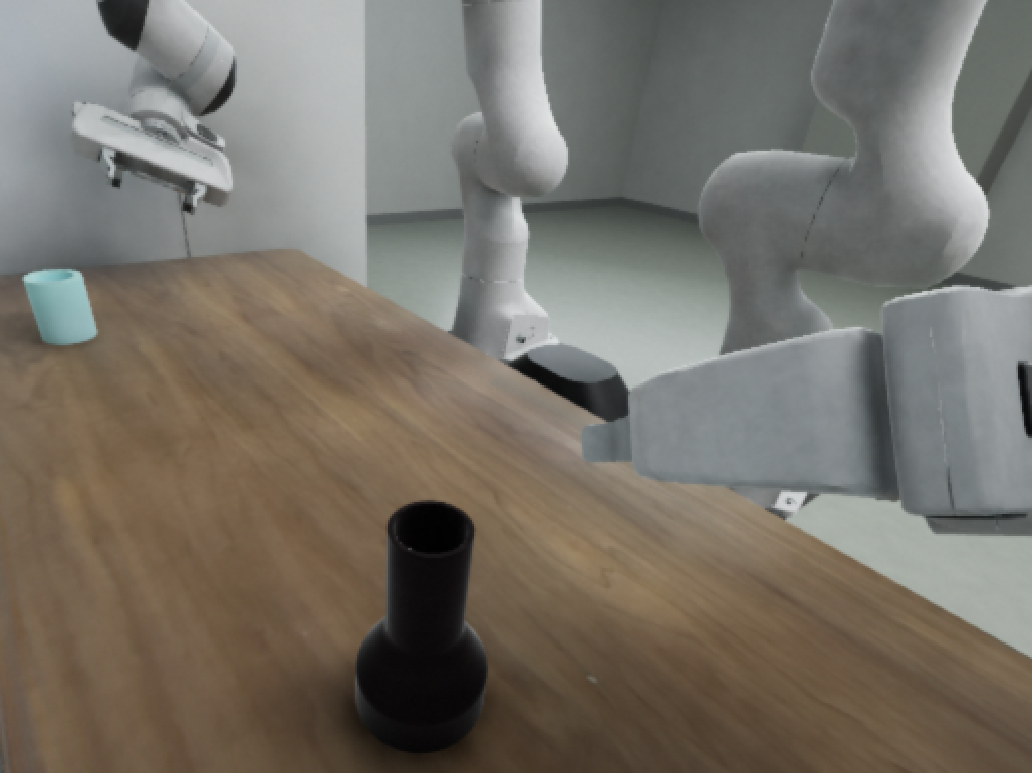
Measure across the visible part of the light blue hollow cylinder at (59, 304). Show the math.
Real size ≈ 10.0 cm
Edge pixels: (50, 269), (70, 343)
Size in pixels = √((70 - 50)² + (343 - 269)²) = 77 px
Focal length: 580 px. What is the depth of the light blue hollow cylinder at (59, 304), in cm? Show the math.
Depth = focal length · real size / size in pixels = 580 · 10.0 / 77 = 75.3 cm
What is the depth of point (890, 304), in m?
0.17
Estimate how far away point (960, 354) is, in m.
0.15
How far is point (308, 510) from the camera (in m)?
0.50
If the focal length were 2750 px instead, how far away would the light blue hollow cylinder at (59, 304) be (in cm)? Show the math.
Depth = focal length · real size / size in pixels = 2750 · 10.0 / 77 = 357.1 cm
